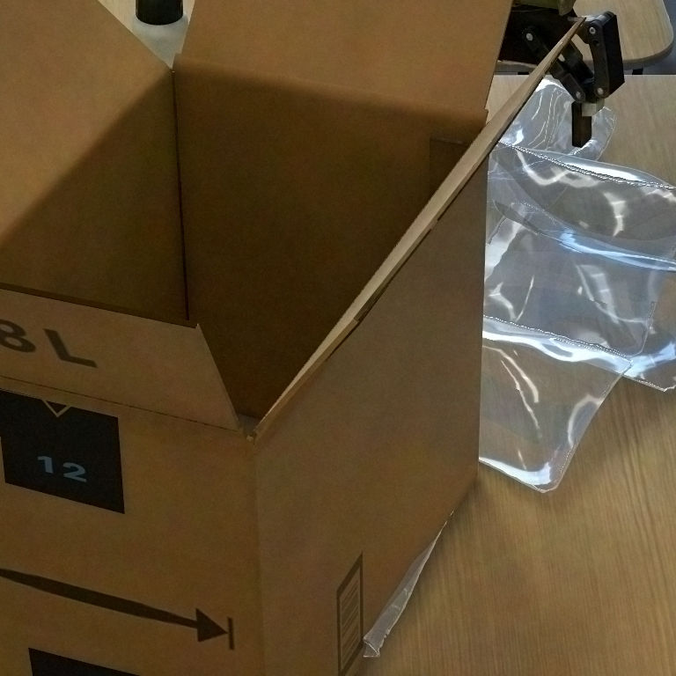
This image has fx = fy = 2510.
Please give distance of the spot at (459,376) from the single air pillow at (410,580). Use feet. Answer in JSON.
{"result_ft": 0.4}
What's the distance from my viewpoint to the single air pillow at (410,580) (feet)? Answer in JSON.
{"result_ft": 5.0}
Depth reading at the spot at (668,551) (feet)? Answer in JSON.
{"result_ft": 5.2}
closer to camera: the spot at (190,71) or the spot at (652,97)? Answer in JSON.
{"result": "spot at (190,71)"}
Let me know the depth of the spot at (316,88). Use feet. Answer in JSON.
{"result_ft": 5.0}
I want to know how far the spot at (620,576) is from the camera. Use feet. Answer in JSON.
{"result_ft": 5.1}
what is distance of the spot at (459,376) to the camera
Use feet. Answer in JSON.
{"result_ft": 5.1}
